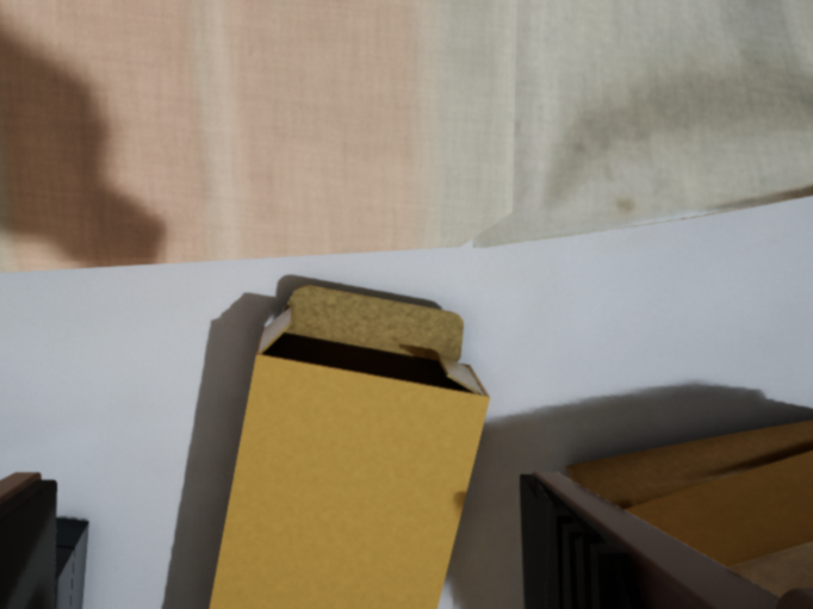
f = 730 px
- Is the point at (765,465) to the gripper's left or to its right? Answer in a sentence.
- Relative to my fingers, the point at (765,465) is on my right.
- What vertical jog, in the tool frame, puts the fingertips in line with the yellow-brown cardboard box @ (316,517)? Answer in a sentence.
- The up/down offset of the yellow-brown cardboard box @ (316,517) from the tool axis, in the end effector's frame, is 55 millimeters down.
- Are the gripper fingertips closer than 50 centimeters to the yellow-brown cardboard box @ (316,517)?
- yes
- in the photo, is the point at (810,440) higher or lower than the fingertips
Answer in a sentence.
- The point at (810,440) is higher in the photo.
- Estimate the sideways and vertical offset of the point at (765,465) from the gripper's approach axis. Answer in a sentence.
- The sideways and vertical offset from the gripper's axis to the point at (765,465) is 193 millimeters right and 28 millimeters down.
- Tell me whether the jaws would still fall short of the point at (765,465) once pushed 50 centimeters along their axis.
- no
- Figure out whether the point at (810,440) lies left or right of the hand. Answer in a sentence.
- In the photo, the point at (810,440) is found to the right of the gripper.
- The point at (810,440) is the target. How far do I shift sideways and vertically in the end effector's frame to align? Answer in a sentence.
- The alignment correction needed for the point at (810,440) in the gripper's own frame is 214 millimeters right and 19 millimeters down.
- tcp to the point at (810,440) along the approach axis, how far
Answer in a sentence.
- The remaining forward travel before the fingers are even with the point at (810,440) is 192 millimeters.
